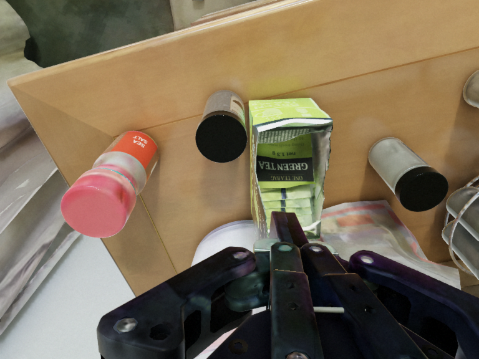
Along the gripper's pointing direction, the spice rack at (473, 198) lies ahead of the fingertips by 7.0 inches.
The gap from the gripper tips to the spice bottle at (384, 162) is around 8.7 inches.
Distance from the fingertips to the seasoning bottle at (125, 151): 8.0 inches.
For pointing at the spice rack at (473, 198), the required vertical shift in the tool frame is down.
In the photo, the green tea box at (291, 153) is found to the right of the gripper.
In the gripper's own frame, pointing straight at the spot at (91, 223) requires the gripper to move down.
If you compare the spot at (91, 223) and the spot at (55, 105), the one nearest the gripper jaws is the spot at (91, 223).
